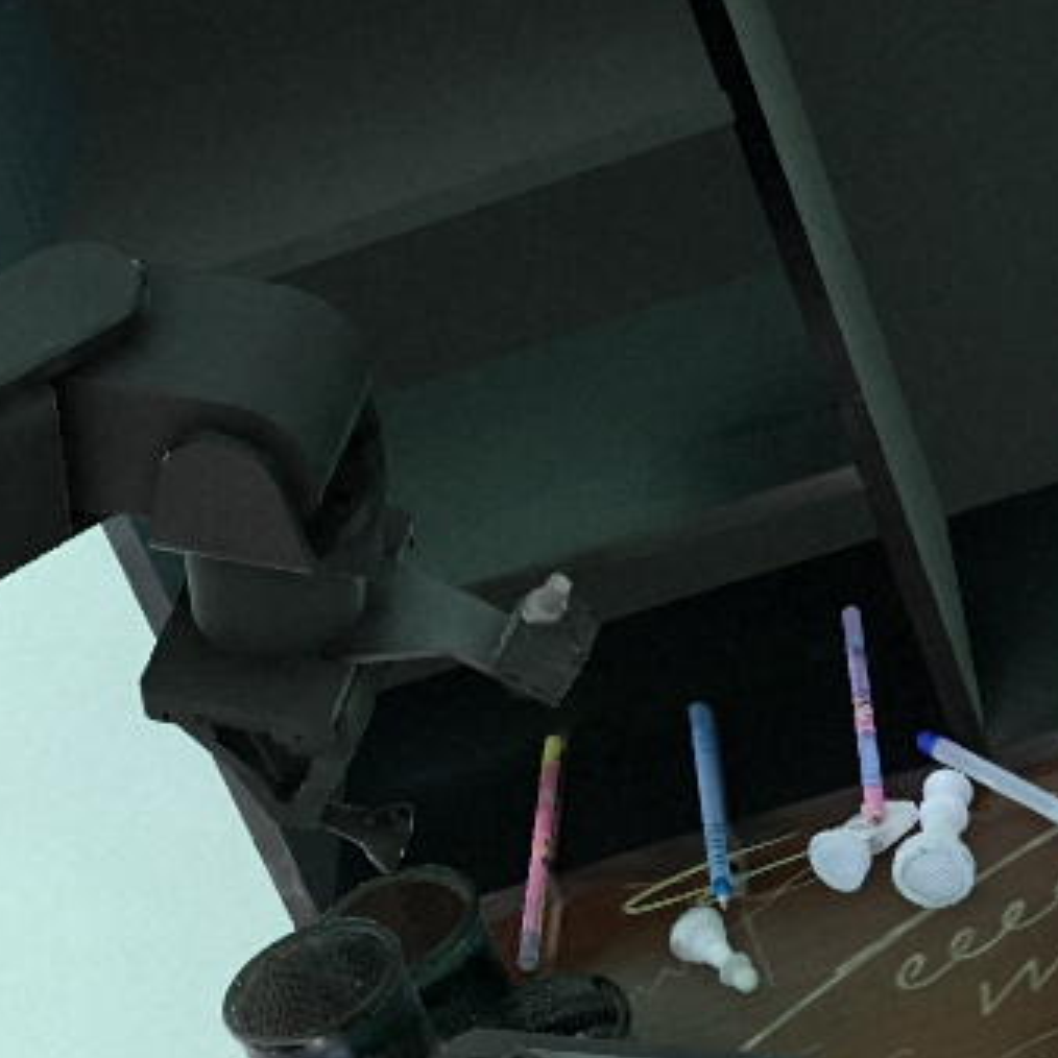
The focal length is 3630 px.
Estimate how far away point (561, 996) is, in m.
1.274
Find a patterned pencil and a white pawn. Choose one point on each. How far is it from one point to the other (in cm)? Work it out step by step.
Patterned pencil: pixel (868, 718), depth ≈ 136.2 cm
White pawn: pixel (699, 934), depth ≈ 129.6 cm
Offset across the image ≈ 10.4 cm
Depth offset = 136.2 − 129.6 = 6.6 cm
Straight-line distance = √(offset across the image² + depth offset²) = √(10.4² + 6.6²) = 12.3 cm
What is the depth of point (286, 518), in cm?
110.8
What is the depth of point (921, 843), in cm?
127.2
